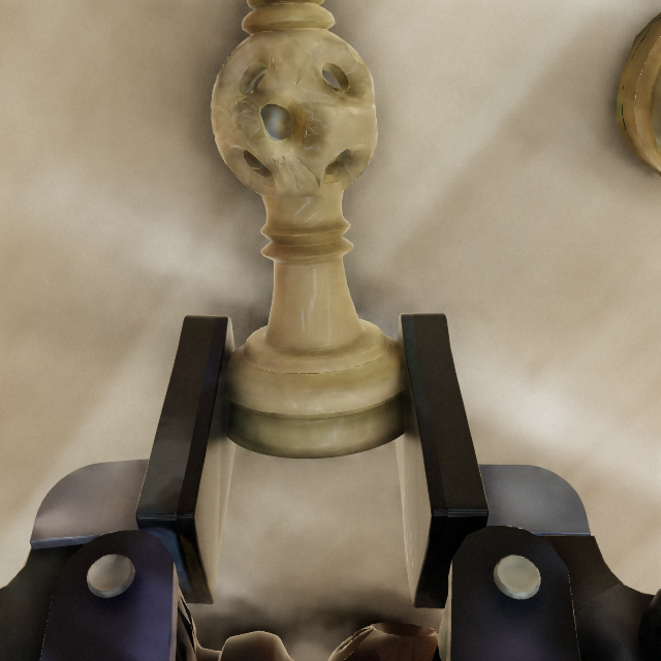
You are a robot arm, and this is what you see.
1. Can you tell how far the spot at (201, 149) is from the camera?
A) 225 mm
B) 56 mm
C) 112 mm
C
2. How far does the spot at (11, 230) lie from the point of view of this shot?
A) 207 mm
B) 640 mm
C) 363 mm
D) 117 mm
D
3. Length of the straight line joining the spot at (535, 337) and the spot at (411, 372)?
A) 39 mm
B) 79 mm
C) 55 mm
A
4. What is the depth value of the spot at (411, 372)?
A) 96 mm
B) 66 mm
C) 46 mm
D) 32 mm
A
5. what is distance of the spot at (535, 337) to the camera
A) 125 mm
B) 58 mm
A
6. Let me know the depth of the spot at (526, 489).
A) 86 mm
B) 296 mm
C) 159 mm
D) 46 mm
A
7. Find the distance between the spot at (92, 201) and the camera.
A) 115 mm
B) 62 mm
A
8. Give me the range from the camera to the spot at (615, 401).
A) 131 mm
B) 48 mm
C) 79 mm
A
